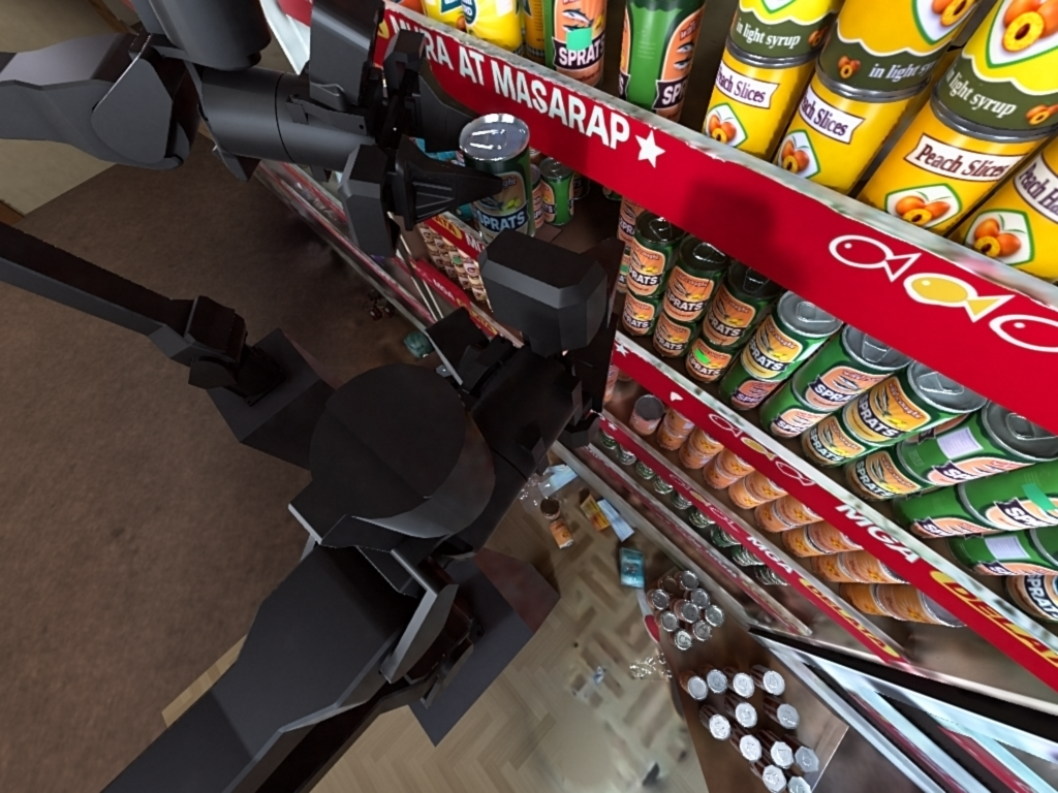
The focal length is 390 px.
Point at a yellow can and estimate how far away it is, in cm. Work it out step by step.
Position in the image: (766, 112)
Opposite edges: (718, 74), (794, 107)
Size in pixels = sqrt((794 - 718)^2 + (107 - 74)^2) = 83 px
Real size ≈ 5.1 cm
Distance = focal length * real size / size in pixels = 390 * 5.1 / 83 = 24.0 cm
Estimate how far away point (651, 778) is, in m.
1.046
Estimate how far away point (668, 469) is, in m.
0.724
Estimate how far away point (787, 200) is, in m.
0.243
